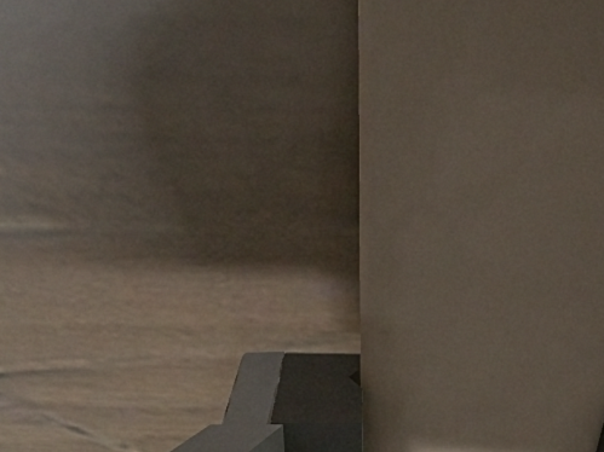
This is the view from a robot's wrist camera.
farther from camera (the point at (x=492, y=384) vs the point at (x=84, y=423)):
the point at (x=84, y=423)
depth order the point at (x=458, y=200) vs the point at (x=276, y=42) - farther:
the point at (x=276, y=42)
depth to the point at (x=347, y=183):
0.09m
